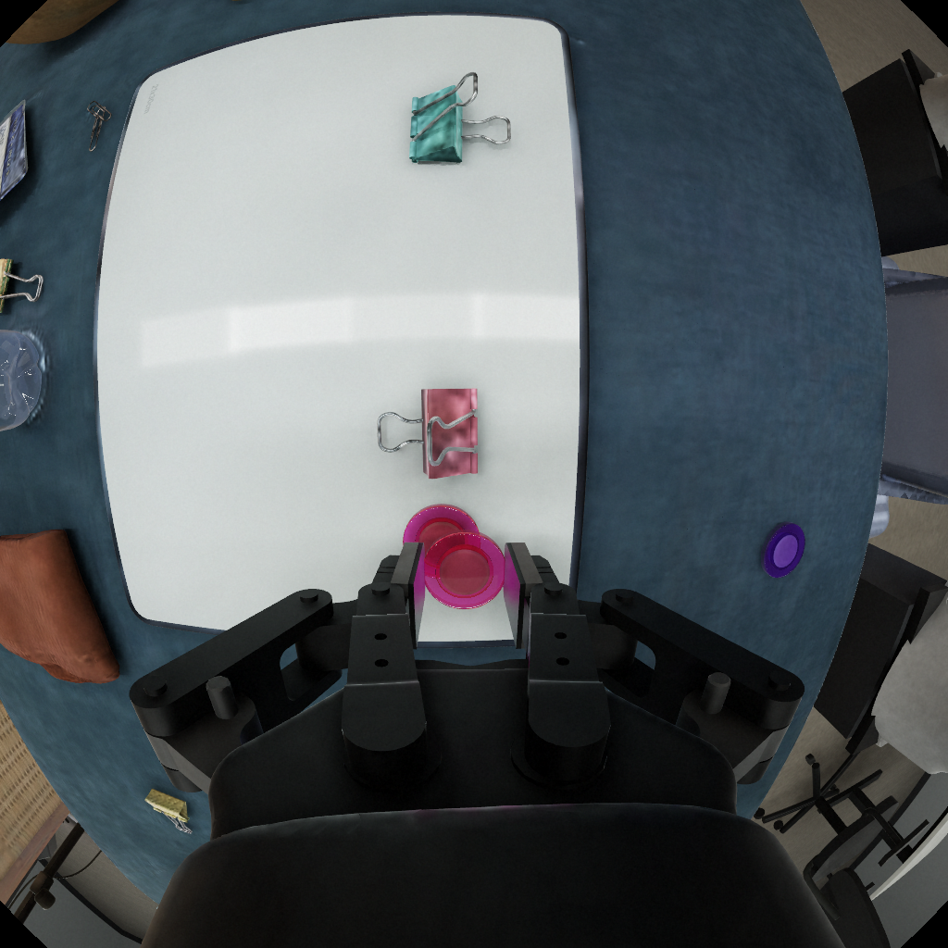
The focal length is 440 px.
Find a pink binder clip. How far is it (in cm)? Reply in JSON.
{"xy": [442, 415], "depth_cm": 15.4}
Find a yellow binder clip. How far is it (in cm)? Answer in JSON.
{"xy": [176, 804], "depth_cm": 20.8}
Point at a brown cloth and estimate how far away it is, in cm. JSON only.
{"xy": [47, 628], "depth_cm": 15.0}
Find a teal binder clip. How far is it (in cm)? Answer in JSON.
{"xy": [441, 107], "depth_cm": 12.9}
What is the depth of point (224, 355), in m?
0.15
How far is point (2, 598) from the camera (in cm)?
15.2
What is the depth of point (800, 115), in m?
0.14
